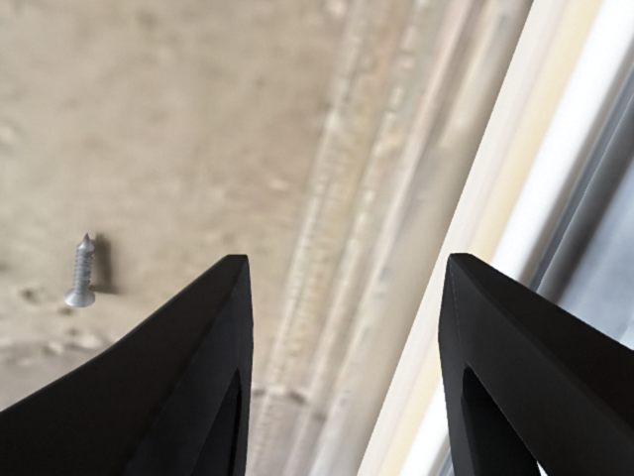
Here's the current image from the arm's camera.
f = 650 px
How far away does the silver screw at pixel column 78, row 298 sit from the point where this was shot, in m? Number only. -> 0.162
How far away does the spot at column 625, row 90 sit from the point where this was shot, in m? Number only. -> 0.093
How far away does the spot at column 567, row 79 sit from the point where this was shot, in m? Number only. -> 0.110
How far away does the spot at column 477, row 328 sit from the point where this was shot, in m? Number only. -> 0.067
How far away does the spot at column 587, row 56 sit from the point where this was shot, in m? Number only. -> 0.104
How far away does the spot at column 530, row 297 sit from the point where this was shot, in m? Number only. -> 0.063
